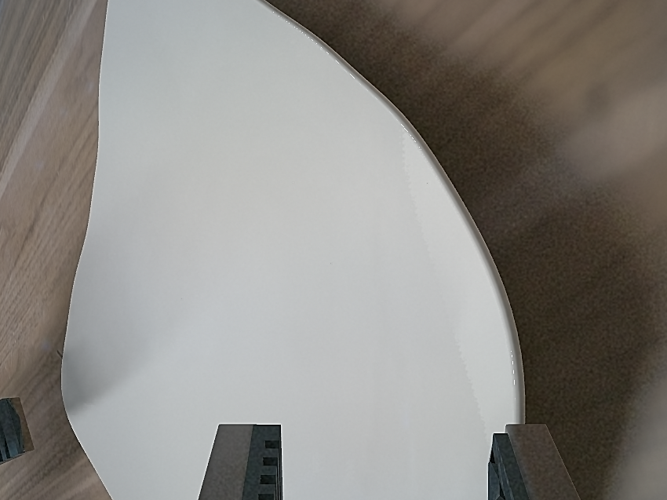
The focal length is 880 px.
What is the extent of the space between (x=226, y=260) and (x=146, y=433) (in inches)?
3.66

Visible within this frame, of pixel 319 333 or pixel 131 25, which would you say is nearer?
pixel 319 333

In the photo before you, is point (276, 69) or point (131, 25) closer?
point (276, 69)

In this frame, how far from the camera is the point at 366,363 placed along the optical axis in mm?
219

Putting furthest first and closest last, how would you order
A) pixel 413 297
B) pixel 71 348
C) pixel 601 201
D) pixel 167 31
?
1. pixel 71 348
2. pixel 167 31
3. pixel 413 297
4. pixel 601 201

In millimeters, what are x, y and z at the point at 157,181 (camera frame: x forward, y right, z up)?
(301, -60, 23)

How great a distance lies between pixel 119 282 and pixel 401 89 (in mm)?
161

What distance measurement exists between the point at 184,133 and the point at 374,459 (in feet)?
0.400

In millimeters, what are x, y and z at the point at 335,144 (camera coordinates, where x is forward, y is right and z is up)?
(213, 0, 25)

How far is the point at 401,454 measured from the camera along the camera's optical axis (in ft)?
0.684

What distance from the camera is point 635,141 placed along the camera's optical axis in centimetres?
16.3

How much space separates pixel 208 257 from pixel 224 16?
0.264ft

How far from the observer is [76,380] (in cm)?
35.5

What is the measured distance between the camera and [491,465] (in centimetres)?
12.3

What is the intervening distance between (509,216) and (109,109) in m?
0.171

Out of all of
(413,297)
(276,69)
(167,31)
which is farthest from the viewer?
(167,31)

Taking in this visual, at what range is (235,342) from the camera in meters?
0.277

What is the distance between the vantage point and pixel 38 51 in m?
0.424

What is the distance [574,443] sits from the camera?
182 millimetres

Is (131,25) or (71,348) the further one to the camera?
(71,348)

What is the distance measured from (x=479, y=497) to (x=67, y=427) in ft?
1.076

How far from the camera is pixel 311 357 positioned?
0.242 metres

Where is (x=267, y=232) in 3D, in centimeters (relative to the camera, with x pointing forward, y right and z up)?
(25.3, -1.9, 0.5)
